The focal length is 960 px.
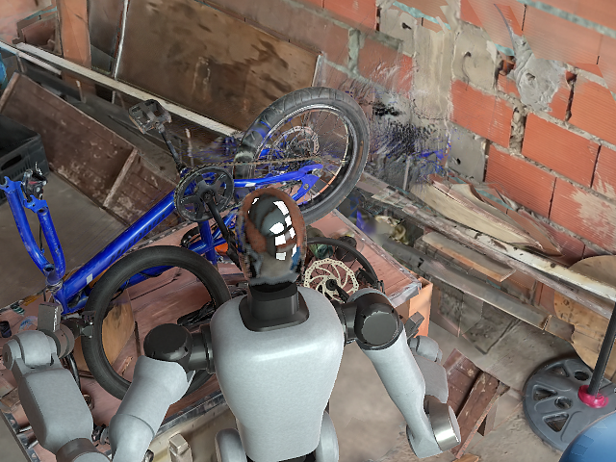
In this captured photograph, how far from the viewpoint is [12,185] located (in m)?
2.10

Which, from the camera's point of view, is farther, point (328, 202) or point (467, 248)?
point (467, 248)

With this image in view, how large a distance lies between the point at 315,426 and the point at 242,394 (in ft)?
0.74

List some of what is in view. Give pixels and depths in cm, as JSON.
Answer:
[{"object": "wooden plank", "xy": [497, 266], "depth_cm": 353.7}, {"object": "black tire", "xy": [99, 304], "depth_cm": 226.9}]

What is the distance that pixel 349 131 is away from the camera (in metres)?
2.48

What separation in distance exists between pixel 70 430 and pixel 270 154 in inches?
35.58

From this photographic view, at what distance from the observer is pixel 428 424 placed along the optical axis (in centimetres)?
217.2

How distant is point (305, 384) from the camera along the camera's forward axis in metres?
1.95

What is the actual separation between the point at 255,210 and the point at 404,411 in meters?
0.65

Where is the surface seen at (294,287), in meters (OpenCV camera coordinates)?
(-0.028, 0.113, 1.923)

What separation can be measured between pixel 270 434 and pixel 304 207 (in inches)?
27.81

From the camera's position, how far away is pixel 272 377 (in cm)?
191.2

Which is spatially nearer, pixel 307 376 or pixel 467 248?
pixel 307 376

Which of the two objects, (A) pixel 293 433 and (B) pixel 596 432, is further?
(B) pixel 596 432

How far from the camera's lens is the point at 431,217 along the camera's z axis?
3.77 m

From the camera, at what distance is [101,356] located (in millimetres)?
2299

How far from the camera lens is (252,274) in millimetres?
1827

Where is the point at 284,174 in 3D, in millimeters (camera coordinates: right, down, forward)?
(-58, -139, 2368)
